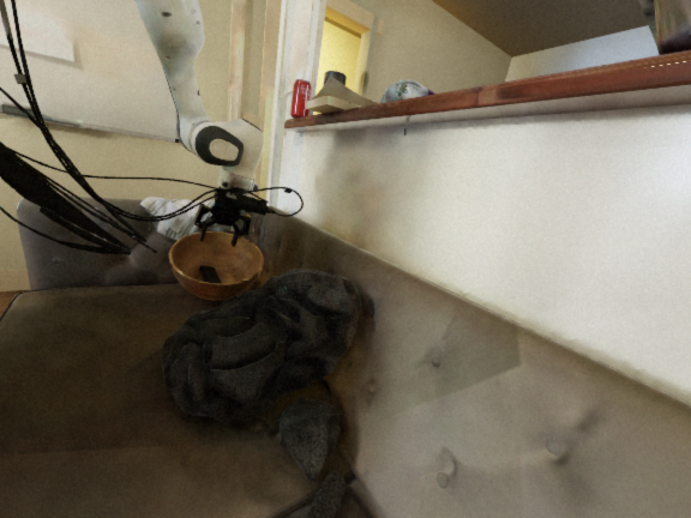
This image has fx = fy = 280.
Could you work out the distance between the red soda can at (300, 96) and the dark grey blanket at (221, 378) (inches)? Roughly is fine.
Answer: 37
For this image, is the camera closer to the dark grey blanket at (221, 378) or not, when compared with the red soda can at (300, 96)? (yes/no)
Answer: yes
What's the distance from my viewpoint to the spot at pixel (485, 131) (inches)? Roughly is fine.
Answer: 22
Does the spot at pixel (138, 482) lie beyond 40 in of the camera? (yes/no)
Answer: no
How far does the spot at pixel (139, 161) sit from the spot at pixel (680, 212) (inches)? Roughly is fine.
Answer: 87
Let me know the depth of the spot at pixel (508, 305). Answer in inches. Roughly is fine.
Answer: 21
